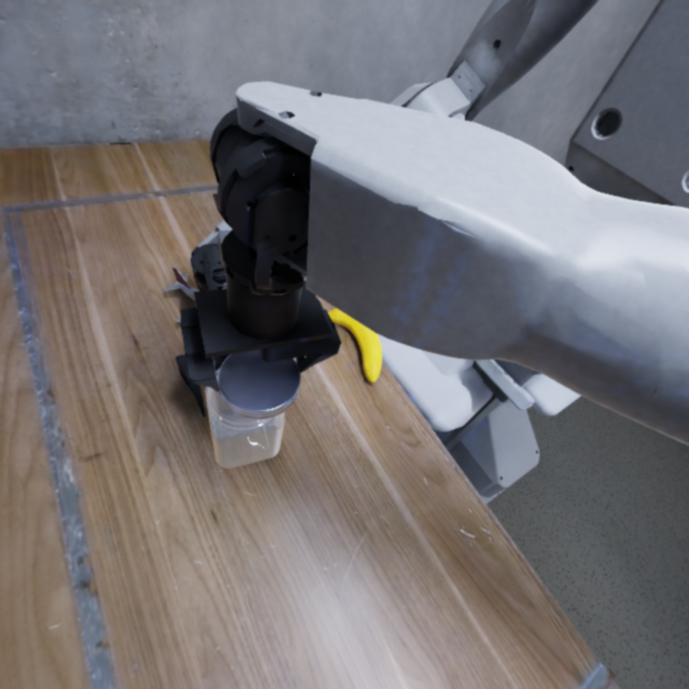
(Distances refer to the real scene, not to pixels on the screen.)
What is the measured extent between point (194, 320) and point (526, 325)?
10.13 inches

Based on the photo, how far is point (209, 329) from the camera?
11.45 inches

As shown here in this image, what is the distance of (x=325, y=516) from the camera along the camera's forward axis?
0.47 m

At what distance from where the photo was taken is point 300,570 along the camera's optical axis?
1.413 feet

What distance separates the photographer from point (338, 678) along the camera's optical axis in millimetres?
379

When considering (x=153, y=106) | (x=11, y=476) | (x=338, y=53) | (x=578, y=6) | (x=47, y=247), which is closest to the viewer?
(x=11, y=476)

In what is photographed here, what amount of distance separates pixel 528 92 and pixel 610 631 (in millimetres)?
1959

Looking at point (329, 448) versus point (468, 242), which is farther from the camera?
point (329, 448)

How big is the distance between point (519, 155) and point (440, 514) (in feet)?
1.51

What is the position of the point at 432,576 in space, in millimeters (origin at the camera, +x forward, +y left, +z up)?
(455, -108, -285)

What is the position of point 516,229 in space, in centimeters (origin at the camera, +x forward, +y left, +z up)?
(14.4, -6.7, 4.5)

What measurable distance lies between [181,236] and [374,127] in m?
0.66

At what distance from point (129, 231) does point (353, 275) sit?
69.0cm

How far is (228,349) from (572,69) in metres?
1.86

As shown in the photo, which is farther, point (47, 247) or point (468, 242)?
point (47, 247)

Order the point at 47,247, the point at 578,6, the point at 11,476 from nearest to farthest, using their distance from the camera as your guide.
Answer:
the point at 11,476, the point at 578,6, the point at 47,247

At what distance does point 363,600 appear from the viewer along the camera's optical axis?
42.5 centimetres

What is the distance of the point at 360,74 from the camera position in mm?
1054

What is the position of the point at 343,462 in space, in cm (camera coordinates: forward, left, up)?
(52.0, 0.1, -16.6)

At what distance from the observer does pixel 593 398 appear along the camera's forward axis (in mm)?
186

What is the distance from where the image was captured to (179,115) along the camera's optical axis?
0.91 m

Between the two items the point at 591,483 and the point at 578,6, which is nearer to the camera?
the point at 578,6

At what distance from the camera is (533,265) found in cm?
14.8
